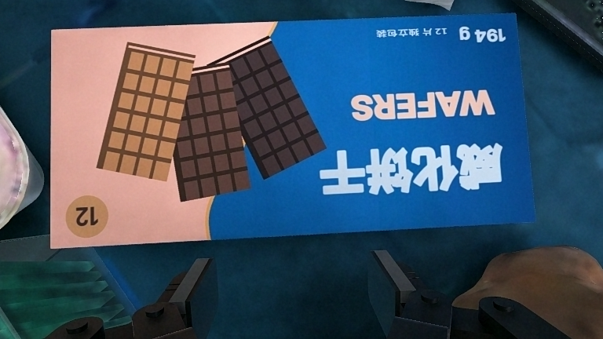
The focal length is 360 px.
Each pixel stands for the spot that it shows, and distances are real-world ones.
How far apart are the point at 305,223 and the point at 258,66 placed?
2.88 inches

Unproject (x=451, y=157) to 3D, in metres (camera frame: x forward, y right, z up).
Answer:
(0.162, 0.067, 0.005)

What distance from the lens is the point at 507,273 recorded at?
165 millimetres

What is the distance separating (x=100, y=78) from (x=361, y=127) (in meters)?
0.118

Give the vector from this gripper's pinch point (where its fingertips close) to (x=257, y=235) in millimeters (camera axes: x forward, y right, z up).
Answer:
(9, -16, 16)

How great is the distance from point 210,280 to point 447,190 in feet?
0.350

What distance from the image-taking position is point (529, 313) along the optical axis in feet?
0.315

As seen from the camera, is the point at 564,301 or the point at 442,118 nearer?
the point at 564,301

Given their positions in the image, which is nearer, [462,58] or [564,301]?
[564,301]

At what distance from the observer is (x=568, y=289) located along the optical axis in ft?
0.465

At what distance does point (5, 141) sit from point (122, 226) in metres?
0.058

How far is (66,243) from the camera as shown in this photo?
0.507ft

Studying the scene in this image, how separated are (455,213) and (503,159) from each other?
33 mm

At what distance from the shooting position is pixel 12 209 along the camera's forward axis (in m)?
0.150

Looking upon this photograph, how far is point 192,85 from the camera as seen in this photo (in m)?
0.162

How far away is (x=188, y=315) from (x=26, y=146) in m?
0.154

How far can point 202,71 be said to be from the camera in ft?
0.535

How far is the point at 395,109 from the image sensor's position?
0.164m

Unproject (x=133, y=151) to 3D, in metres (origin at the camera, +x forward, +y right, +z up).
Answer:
(0.159, -0.073, 0.008)

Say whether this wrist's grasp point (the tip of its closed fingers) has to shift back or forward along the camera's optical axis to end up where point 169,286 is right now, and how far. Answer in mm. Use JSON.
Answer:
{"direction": "back", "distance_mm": 19}

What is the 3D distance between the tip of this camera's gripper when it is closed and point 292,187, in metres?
0.038

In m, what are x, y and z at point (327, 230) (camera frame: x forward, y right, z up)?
(0.158, 0.011, -0.026)

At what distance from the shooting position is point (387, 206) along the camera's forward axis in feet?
0.523

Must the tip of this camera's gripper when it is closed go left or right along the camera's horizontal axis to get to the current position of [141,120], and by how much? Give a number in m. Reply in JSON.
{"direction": "left", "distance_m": 0.067}
